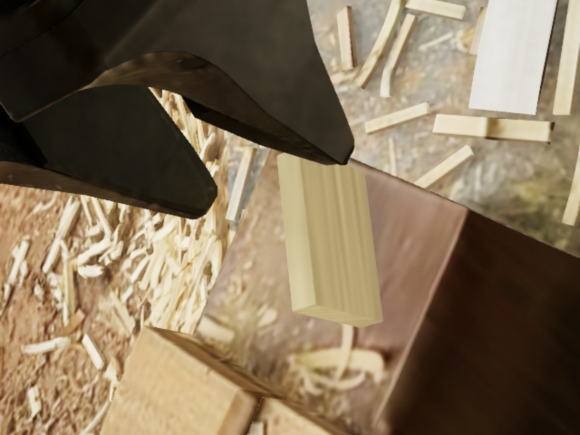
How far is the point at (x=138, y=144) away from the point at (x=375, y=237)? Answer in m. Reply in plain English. The distance from the point at (x=138, y=144) to the point at (x=375, y=237) is 0.073 m.
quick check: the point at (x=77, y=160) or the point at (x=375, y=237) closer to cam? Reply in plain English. Comparing the point at (x=77, y=160) and the point at (x=375, y=237), the smaller distance from the camera belongs to the point at (x=77, y=160).
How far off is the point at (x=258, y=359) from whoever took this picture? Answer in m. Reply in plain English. The camera is separated from the point at (x=258, y=359) by 0.391 m.
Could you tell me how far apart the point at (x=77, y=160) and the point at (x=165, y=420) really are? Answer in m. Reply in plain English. Going straight from the point at (x=77, y=160) to the point at (x=165, y=420) covers 0.091 m.
